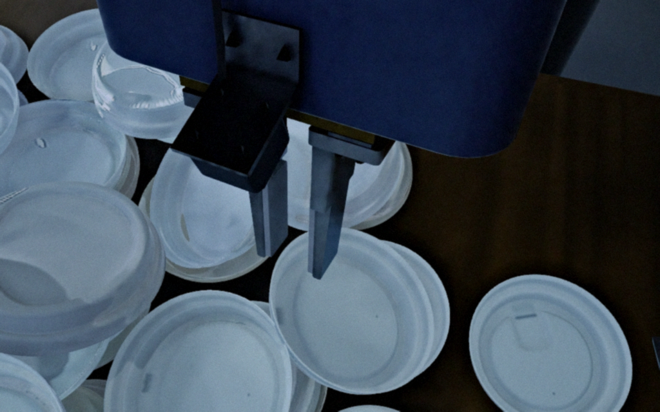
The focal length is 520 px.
Along the camera's viewing axis, the white lid at (526, 319) is 29.2 cm out.
Of the two, point (26, 182) and point (325, 13), the one nearest the camera is point (325, 13).
Along the camera's viewing axis, point (408, 177) is 31.1 cm out.
Point (339, 369) has a depth from the camera of 25.5 cm.
